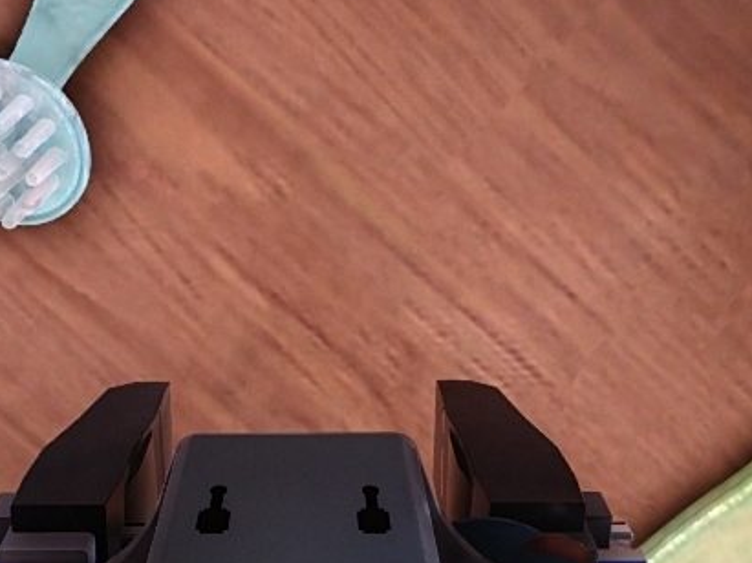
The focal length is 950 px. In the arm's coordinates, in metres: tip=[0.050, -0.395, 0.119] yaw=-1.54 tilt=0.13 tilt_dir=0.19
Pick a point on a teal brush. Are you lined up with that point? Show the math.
Teal brush: pixel (0, 172)
Spot straight below the gripper: (310, 340)
Gap right in the image ≈ -0.064 m
Gap up in the image ≈ 0.046 m
Image right, in the arm's axes = (cos(yaw), sin(yaw)) = (cos(-1.54), sin(-1.54)) = (0.031, -1.000)
Image up, in the arm's axes = (-sin(yaw), cos(yaw)) = (1.000, 0.031)
Move = gap right * image right + gap up * image up = -0.064 * (0.031, -1.000) + 0.046 * (1.000, 0.031) = (0.044, 0.065) m
Goal = tip + move = (0.050, -0.395) + (0.044, 0.065) = (0.094, -0.330) m
Distance to move = sqrt(0.044^2 + 0.065^2) = 0.078 m
Lined up (within 0.02 m)? 0.078 >= 0.02, so no
